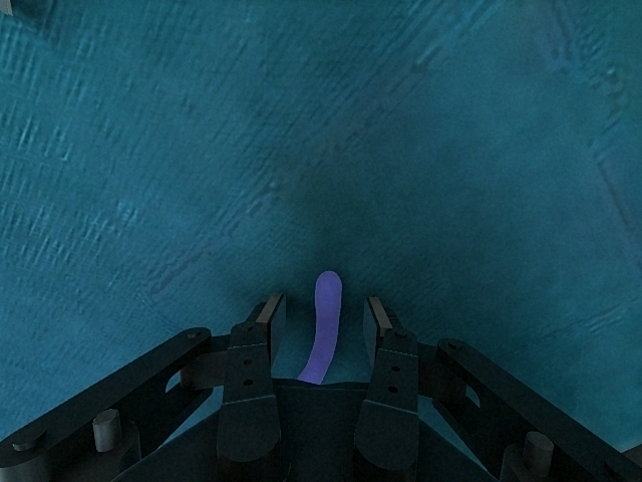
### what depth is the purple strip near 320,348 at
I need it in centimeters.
15.5

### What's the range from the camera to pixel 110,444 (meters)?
0.066

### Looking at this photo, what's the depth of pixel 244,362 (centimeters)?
8.1

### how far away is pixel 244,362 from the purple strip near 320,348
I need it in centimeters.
8.0

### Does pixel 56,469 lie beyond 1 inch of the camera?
yep

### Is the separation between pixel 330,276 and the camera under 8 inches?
yep

